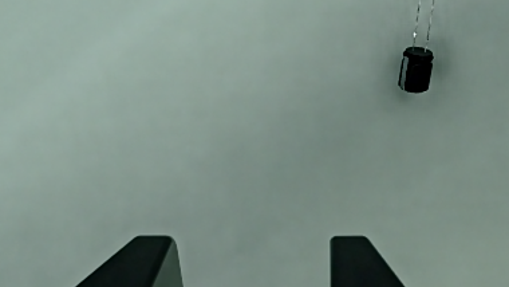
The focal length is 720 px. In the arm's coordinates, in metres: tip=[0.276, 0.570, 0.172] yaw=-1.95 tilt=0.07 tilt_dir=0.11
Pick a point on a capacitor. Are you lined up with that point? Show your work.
Capacitor: pixel (422, 62)
Spot straight below the gripper: (300, 48)
Offset right in the image ≈ 0.025 m
Offset up in the image ≈ -0.001 m
Image right, in the arm's axes = (cos(yaw), sin(yaw)) = (cos(-1.95), sin(-1.95)) = (-0.370, -0.929)
Image up, in the arm's axes = (-sin(yaw), cos(yaw)) = (0.929, -0.370)
Move = offset right * image right + offset up * image up = 0.025 * (-0.370, -0.929) + (-0.001) * (0.929, -0.370) = (-0.010, -0.023) m
Target = tip + move = (0.276, 0.570) + (-0.010, -0.023) = (0.266, 0.547) m
Distance to move = sqrt((-0.010)^2 + (-0.023)^2) = 0.025 m
Lined up (within 0.02 m)? 0.025 >= 0.02, so no
